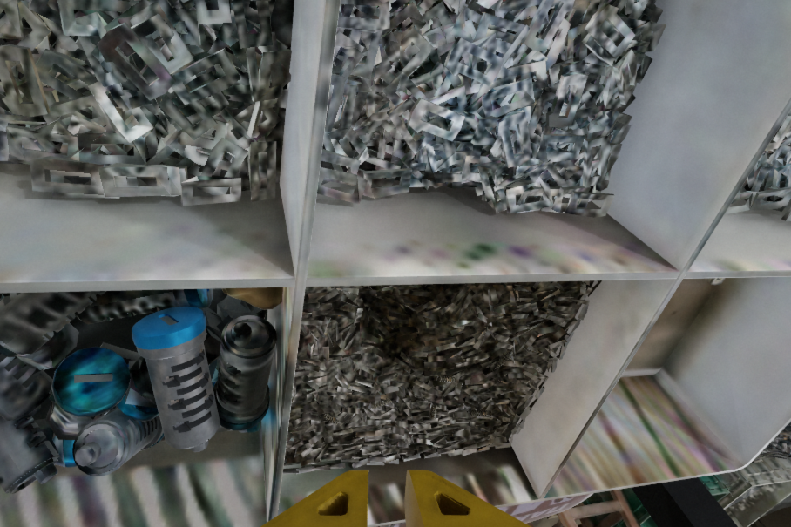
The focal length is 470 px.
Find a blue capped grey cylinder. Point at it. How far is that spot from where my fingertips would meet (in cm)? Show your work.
Where the fingertips would meet: at (386, 485), depth ~ 10.0 cm
Blue capped grey cylinder: at (192, 394), depth ~ 10.3 cm
Forward = object depth - fingertip depth = 10.3 - 10.0 = 0.3 cm
Right of the fingertips ~ -4.2 cm
Down from the fingertips ~ -1.8 cm
Straight-line distance = sqrt(forward**2 + right**2 + down**2) = sqrt(0.3**2 + (-4.2)**2 + (-1.8)**2) = 4.6 cm
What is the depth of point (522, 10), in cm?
9.9
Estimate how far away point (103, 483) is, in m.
0.131
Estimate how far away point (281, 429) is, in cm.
10.1
